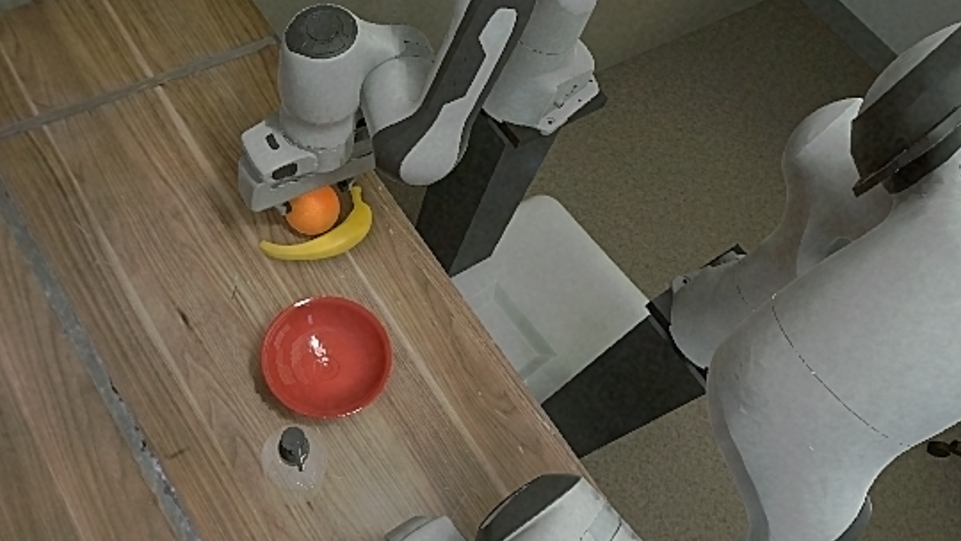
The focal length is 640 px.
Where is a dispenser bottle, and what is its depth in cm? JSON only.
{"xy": [294, 472], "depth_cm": 64.4}
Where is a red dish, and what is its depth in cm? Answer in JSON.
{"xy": [321, 365], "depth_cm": 84.3}
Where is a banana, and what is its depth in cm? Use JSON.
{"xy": [319, 246], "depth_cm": 88.8}
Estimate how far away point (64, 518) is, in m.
0.727
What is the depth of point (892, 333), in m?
0.315
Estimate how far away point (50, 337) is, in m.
0.806
